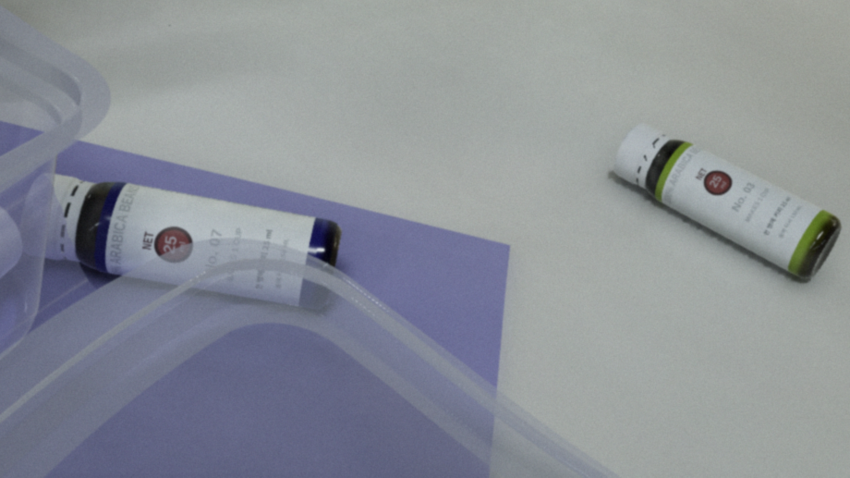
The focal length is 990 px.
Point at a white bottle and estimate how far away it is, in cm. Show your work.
Position in the image: (747, 206)
Opposite edges: (651, 163), (829, 252)
Apparent span = sqrt((829 - 651)^2 + (252 - 163)^2) = 199 px
True span ≈ 6.7 cm
Distance = focal length * true span / apparent span = 990 * 6.7 / 199 = 33.3 cm
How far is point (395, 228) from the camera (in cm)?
30.4
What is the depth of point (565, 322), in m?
0.29
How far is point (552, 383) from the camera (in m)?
0.26
